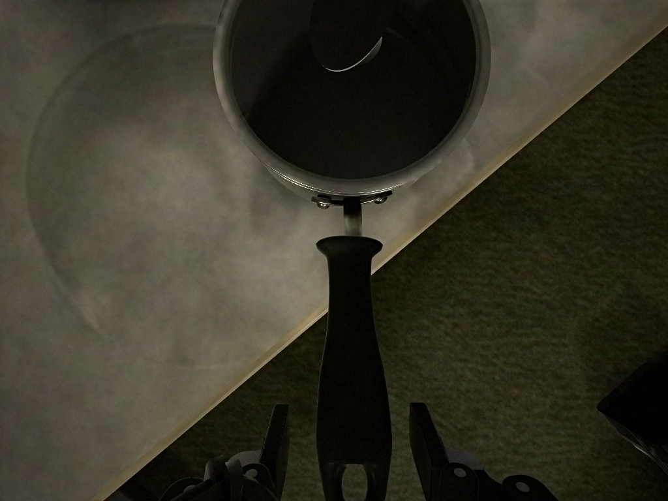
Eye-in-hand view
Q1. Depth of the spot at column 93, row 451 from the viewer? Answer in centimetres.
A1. About 26.2cm.

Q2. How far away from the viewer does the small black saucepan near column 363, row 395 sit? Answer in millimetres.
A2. 162mm from the camera.

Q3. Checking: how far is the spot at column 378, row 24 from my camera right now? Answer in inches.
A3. The spot at column 378, row 24 sits about 5.9in away.

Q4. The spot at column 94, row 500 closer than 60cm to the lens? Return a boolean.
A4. true

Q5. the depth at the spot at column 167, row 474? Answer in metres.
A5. Roughly 0.707m.

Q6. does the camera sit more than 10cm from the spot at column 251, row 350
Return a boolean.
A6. true

